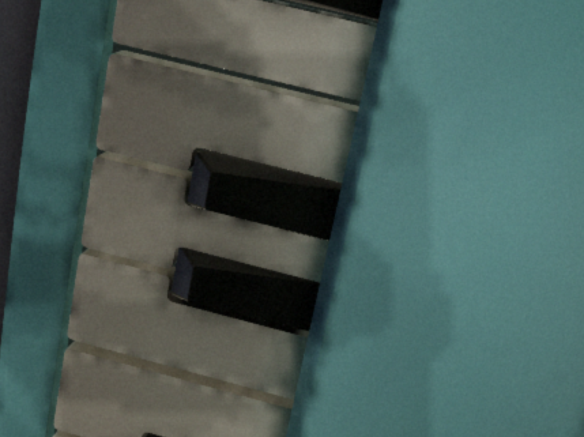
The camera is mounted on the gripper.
(1) Find the distance between the surface at column 193, row 251 and the camera. Measure in centimeters. Round it.
Solution: 15cm
(2) Does the surface at column 558, row 267 lie beyond 10cm of the camera? Return a boolean.
Solution: True
(3) Is the surface at column 8, row 428 nearer than 30cm to the camera or not? Return a boolean.
Solution: True
(4) Tell me how far into the scene the surface at column 135, row 335 sits, measured from the camera. Measure in centimeters. Round it.
Solution: 15cm
